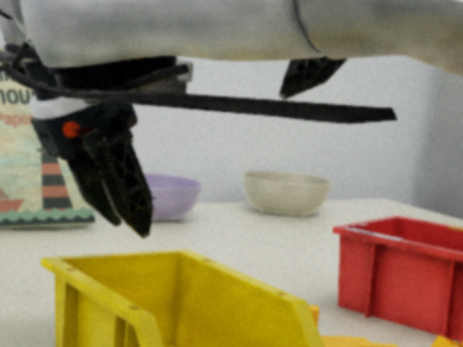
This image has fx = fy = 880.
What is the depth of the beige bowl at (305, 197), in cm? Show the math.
Actual size ≈ 11.9 cm
Edges: (243, 190), (327, 197)
Size in the image = sqrt((327 - 243)^2 + (197 - 190)^2) = 84 px
Depth = focal length * actual size / size in the image = 880 * 11.9 / 84 = 124.7 cm
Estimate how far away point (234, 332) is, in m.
0.60
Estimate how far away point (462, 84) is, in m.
1.47
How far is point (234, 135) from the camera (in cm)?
136.5
